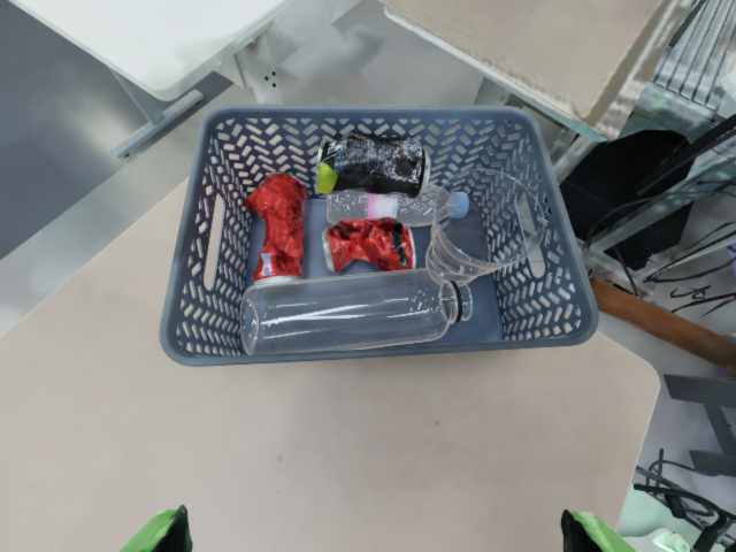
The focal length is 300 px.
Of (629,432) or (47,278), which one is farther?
(47,278)

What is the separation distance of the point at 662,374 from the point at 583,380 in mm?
1307

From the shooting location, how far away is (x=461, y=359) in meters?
0.330

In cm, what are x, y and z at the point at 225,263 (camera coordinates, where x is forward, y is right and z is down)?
(29.3, -13.7, -1.2)

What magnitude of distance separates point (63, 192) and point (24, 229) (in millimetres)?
210

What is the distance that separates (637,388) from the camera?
0.330 m

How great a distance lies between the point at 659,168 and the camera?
785 millimetres

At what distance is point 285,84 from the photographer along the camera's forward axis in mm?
1653

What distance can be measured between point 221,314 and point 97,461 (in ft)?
0.583

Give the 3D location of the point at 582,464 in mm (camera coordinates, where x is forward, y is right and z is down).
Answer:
(300, 213, 186)

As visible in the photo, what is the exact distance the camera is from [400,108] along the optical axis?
28.1 centimetres

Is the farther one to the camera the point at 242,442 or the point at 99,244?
the point at 99,244

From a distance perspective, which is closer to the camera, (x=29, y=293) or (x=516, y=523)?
(x=516, y=523)

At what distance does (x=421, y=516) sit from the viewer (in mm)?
278

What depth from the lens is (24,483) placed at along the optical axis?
0.270 m

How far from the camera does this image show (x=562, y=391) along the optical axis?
1.063 feet

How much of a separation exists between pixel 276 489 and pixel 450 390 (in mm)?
191
